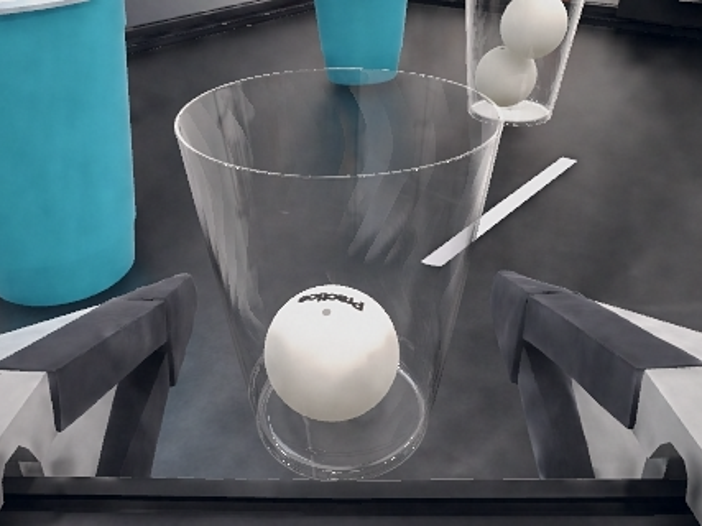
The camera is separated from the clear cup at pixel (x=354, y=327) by 0.140 metres.
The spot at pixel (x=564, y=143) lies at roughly 0.388 metres from the camera.
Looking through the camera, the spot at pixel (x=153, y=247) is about 0.286 metres away.
